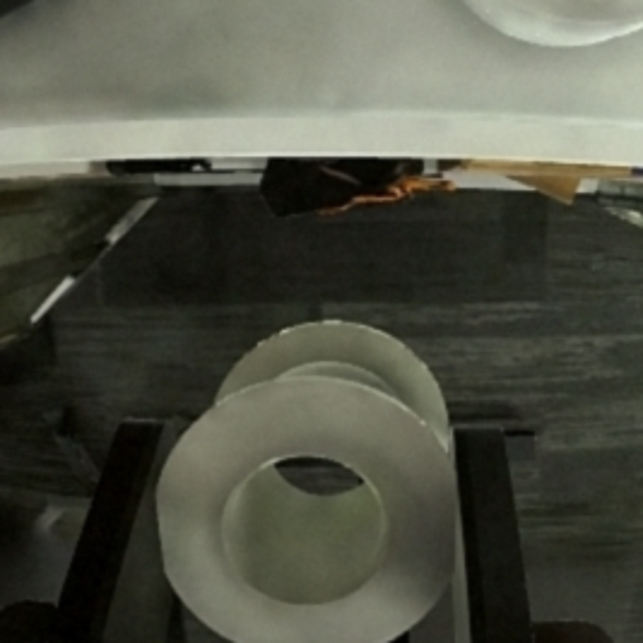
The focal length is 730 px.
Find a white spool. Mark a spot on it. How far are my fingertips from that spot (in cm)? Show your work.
Where the fingertips would meet: at (315, 444), depth ≈ 10.9 cm
White spool: at (297, 564), depth ≈ 10.4 cm
Forward = object depth - fingertip depth = 10.4 - 10.9 = -0.5 cm
Right of the fingertips ≈ -0.3 cm
Down from the fingertips ≈ 1.8 cm
Distance = sqrt(forward^2 + right^2 + down^2) = sqrt((-0.5)^2 + (-0.3)^2 + 1.8^2) = 1.9 cm
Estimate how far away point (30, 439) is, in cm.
160.8
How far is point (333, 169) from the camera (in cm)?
77.5
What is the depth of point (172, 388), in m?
1.585
